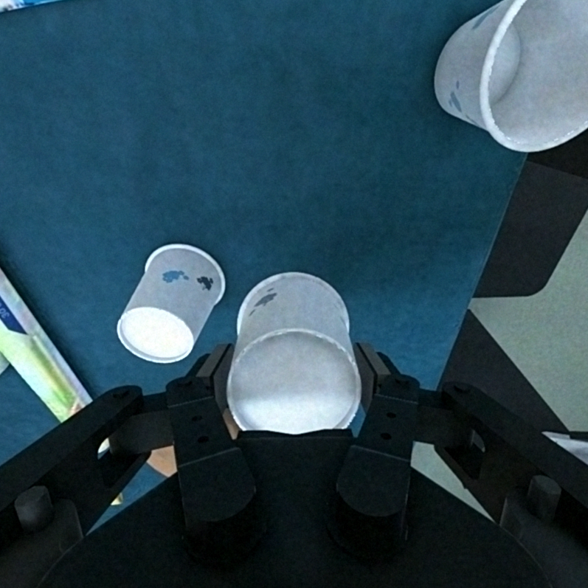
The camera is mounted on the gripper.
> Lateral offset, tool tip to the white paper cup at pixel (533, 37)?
14.7 cm right
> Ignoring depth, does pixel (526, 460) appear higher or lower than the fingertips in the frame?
lower
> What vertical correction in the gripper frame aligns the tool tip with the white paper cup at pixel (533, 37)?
17.4 cm up
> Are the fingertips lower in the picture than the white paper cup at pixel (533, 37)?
yes
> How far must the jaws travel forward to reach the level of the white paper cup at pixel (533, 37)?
approximately 8.3 cm
